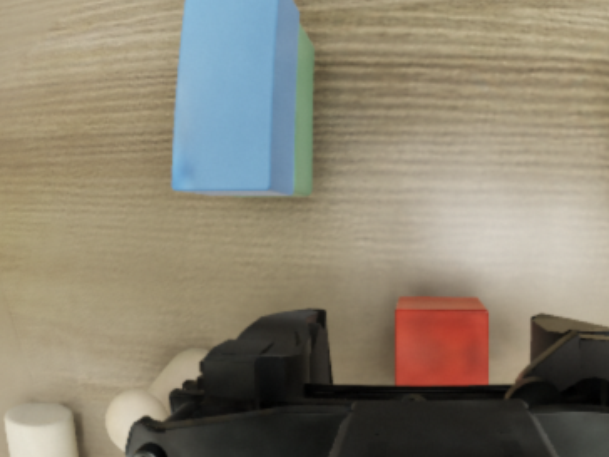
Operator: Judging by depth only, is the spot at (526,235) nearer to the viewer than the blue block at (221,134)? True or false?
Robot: false
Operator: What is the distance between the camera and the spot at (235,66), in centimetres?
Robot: Close to 14.3cm.
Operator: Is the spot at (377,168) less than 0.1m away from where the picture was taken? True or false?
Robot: false
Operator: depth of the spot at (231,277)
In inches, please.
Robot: It's roughly 8.1in from the lens.
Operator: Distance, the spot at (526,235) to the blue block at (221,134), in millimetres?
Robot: 110mm or so.
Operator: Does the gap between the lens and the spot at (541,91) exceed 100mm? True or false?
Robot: true
